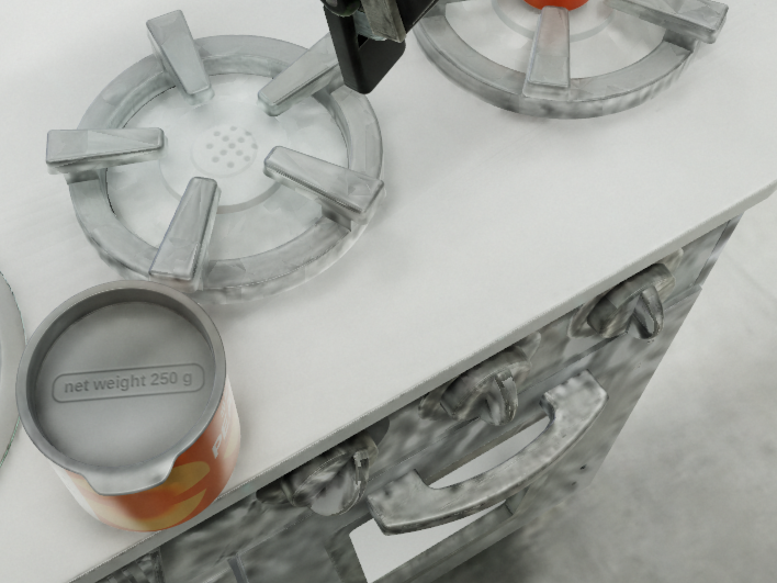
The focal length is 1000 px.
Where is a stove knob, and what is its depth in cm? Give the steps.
Pixel: (640, 321)
Endpoints: (605, 337), (674, 276)
Apparent span = sqrt((674 - 605)**2 + (337 - 276)**2) = 92 px
True span ~ 3.9 cm
Distance = focal length * true span / apparent span = 1000 * 3.9 / 92 = 42.4 cm
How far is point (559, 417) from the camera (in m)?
0.465
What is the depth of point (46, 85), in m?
0.461
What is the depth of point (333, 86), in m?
0.427
